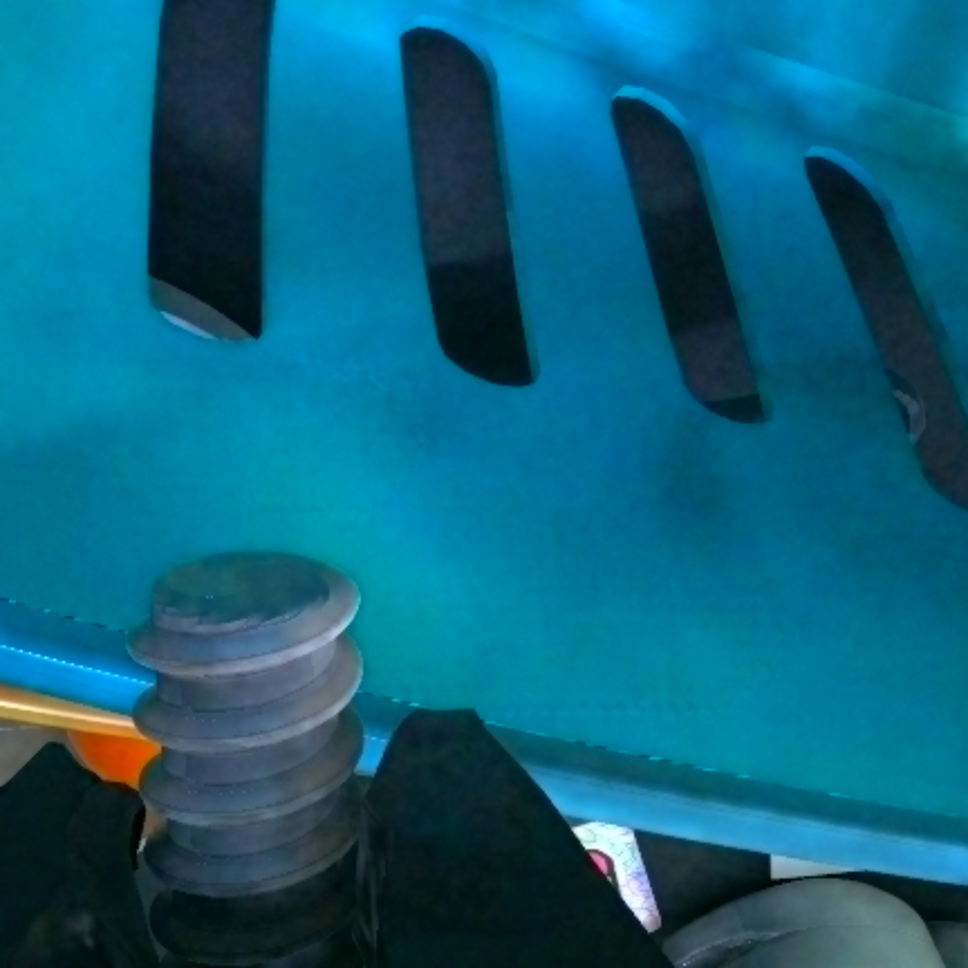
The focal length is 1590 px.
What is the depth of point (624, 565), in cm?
16.4
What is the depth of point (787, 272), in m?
0.216
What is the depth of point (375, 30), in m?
0.215
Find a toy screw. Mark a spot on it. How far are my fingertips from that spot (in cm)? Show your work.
Where the fingertips would meet: pixel (269, 798), depth ≈ 9.0 cm
Toy screw: pixel (256, 774), depth ≈ 7.7 cm
Ahead = object depth - fingertip depth = 7.7 - 9.0 = -1.3 cm
Right of the fingertips ≈ 0.0 cm
Down from the fingertips ≈ -0.4 cm
Straight-line distance = √(ahead² + right² + down²) = √((-1.3)² + 0.0² + (-0.4)²) = 1.4 cm
